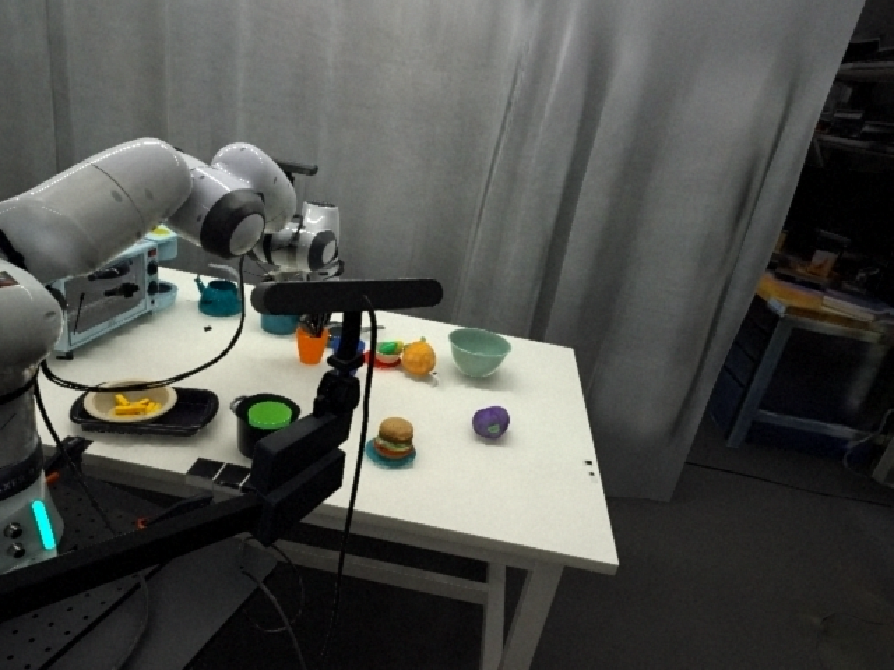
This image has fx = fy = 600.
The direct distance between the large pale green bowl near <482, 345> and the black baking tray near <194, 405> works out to 2.5 feet.
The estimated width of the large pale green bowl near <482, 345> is 0.5 feet.
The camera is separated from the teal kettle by 5.4 feet.
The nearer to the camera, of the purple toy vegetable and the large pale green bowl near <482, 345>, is the purple toy vegetable.
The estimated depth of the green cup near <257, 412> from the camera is 3.8 feet.
